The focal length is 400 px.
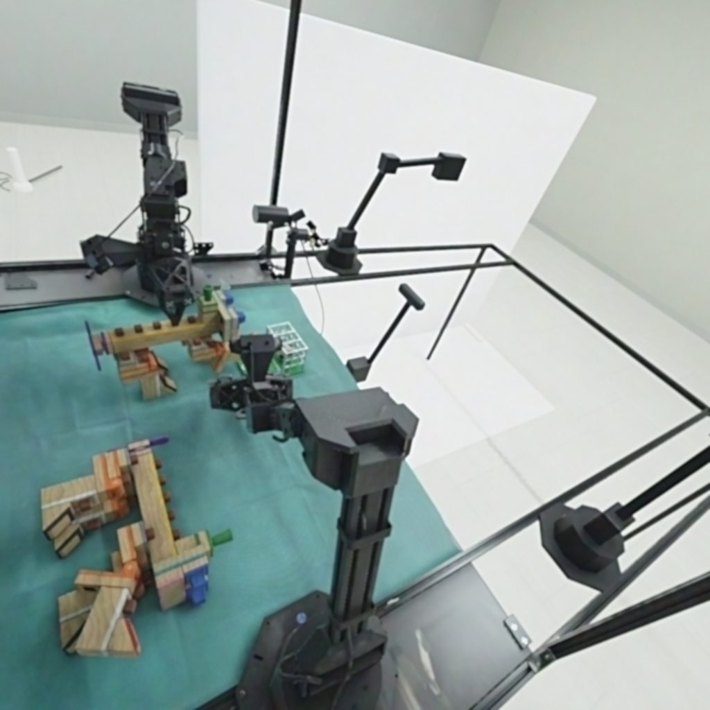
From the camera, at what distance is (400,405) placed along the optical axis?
1.168ft

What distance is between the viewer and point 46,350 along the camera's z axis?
0.84 meters

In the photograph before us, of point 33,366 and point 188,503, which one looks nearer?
point 188,503

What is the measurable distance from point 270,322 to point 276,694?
0.79 metres

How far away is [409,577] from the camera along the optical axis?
680 mm

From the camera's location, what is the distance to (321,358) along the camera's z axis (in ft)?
3.38

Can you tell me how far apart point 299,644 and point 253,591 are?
0.15 m

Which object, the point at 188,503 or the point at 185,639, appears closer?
the point at 185,639

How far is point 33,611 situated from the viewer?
533 millimetres

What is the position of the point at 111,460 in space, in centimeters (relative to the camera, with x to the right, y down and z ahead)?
(-37.0, 16.0, 60.9)

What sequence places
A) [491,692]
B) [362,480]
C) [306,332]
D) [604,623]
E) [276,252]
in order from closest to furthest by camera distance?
1. [362,480]
2. [604,623]
3. [491,692]
4. [306,332]
5. [276,252]

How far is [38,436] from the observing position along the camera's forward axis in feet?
2.31

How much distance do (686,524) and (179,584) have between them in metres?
1.06

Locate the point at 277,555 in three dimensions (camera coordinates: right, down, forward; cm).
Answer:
(-12.7, 33.0, 65.8)

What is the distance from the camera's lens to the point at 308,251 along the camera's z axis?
1.38m

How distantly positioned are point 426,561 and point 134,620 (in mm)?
459

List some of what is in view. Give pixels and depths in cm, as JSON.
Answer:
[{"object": "orange-trimmed wooden block", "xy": [216, 350], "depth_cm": 83.0}, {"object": "toy soccer goal", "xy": [281, 366], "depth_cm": 96.5}]

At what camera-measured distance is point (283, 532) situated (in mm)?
687
